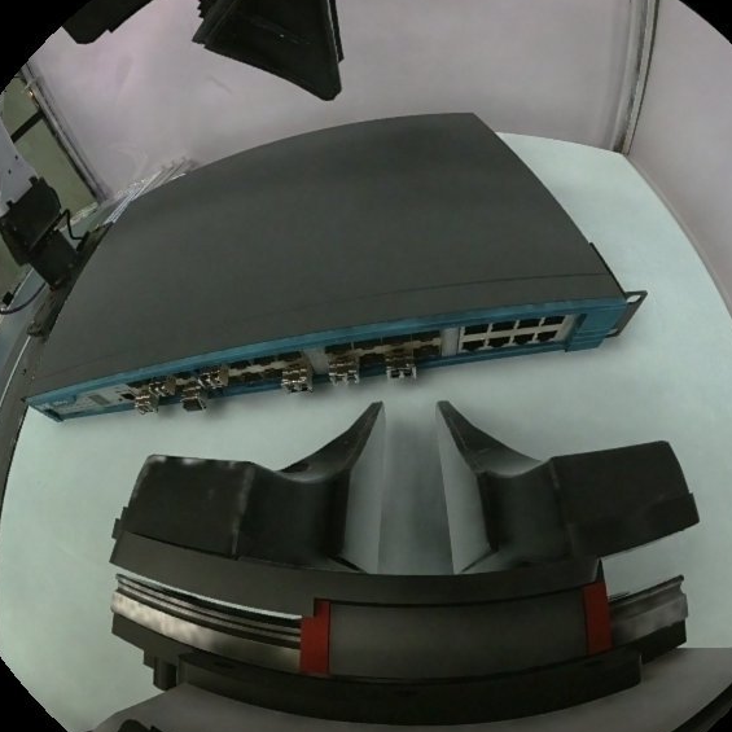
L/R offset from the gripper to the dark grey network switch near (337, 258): Left: 37 mm.
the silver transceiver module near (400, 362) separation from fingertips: 24 mm.
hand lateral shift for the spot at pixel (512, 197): Right: 70 mm.
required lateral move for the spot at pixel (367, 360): Left.
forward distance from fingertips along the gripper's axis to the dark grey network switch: 72 mm.
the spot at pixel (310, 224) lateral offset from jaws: Left: 59 mm.
